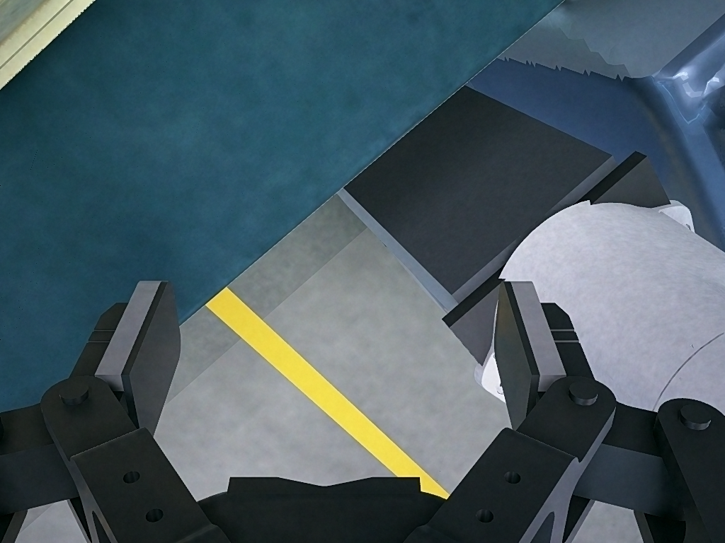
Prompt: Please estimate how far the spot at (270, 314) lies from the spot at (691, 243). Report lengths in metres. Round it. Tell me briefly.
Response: Looks like 0.93 meters.

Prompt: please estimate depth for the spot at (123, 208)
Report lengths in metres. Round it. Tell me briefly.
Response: Depth: 0.41 meters.

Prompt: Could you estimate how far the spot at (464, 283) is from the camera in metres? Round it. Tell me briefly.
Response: The spot at (464, 283) sits about 0.51 meters away.

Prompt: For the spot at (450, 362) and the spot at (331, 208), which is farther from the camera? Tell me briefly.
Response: The spot at (450, 362), by depth.

